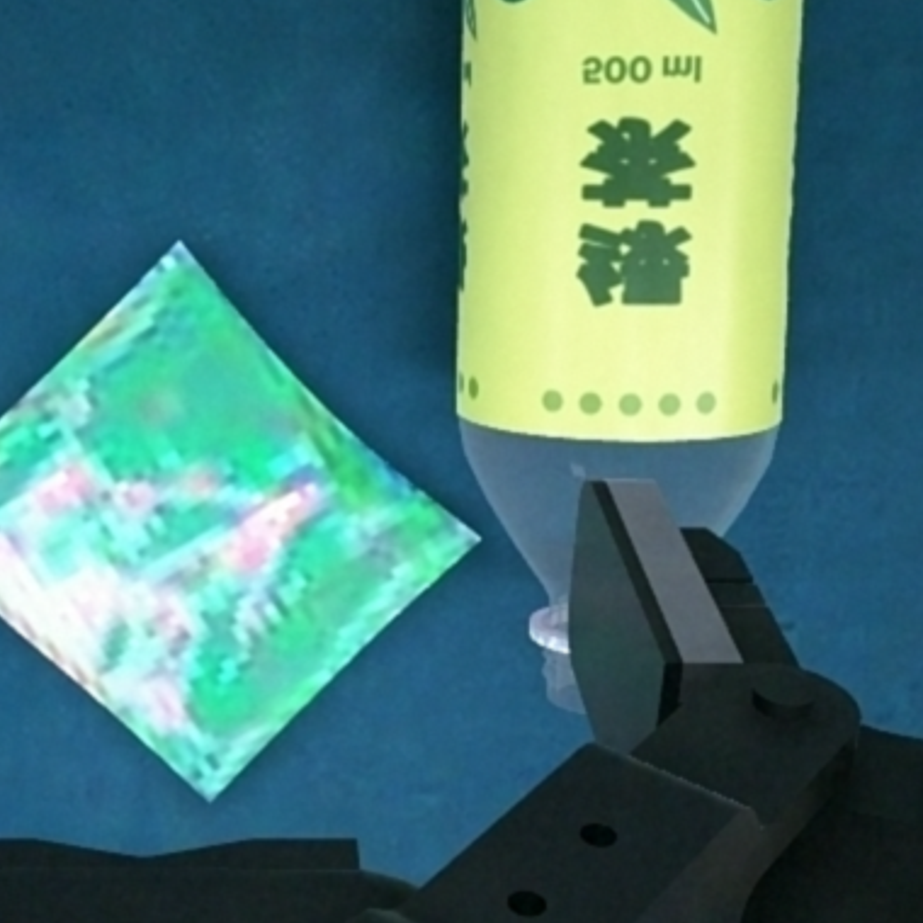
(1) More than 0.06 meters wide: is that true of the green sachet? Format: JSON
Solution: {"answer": true}
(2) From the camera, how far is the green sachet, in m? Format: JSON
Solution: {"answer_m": 0.410}
